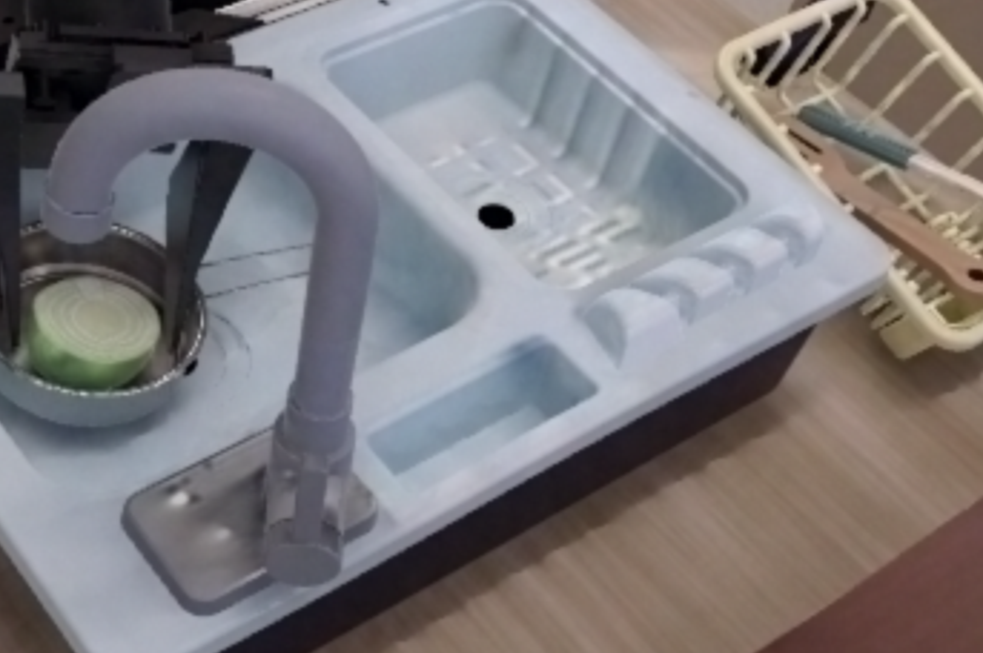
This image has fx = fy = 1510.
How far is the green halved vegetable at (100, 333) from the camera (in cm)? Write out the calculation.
Real size ≈ 5.4 cm
Edge pixels: (29, 333), (160, 333)
Apparent size = 160 − 29 = 131 px
Distance = focal length × real size ÷ apparent size = 1510 × 5.4 ÷ 131 = 62.2 cm
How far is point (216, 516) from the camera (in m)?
0.528
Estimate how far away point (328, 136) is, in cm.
39.8
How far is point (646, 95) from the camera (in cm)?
69.8
